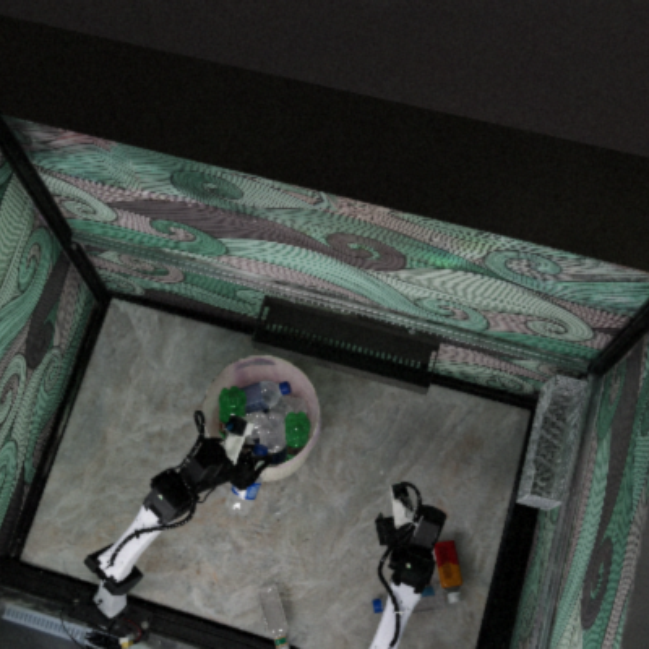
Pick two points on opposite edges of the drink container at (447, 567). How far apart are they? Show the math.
True span ≈ 12.6 cm
Edge pixels: (442, 540), (453, 595)
Span in pixels = √((453 - 442)² + (595 - 540)²) = 56 px
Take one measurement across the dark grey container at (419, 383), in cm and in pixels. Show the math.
True span ≈ 12.2 cm
Edge pixels: (338, 371), (352, 318)
Span in pixels = √((352 - 338)² + (371 - 318)²) = 55 px
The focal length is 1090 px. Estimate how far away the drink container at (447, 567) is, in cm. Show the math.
Depth = focal length × true span / span in pixels = 1090 × 12.6 / 56 = 245.2 cm
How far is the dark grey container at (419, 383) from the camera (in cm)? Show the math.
Depth = focal length × true span / span in pixels = 1090 × 12.2 / 55 = 241.8 cm
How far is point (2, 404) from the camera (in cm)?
243.3
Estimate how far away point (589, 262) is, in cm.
182.1
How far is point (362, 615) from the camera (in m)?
2.555
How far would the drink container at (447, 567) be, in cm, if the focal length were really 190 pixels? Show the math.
Depth = focal length × true span / span in pixels = 190 × 12.6 / 56 = 42.8 cm
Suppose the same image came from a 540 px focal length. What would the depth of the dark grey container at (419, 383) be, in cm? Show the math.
Depth = focal length × true span / span in pixels = 540 × 12.2 / 55 = 119.8 cm
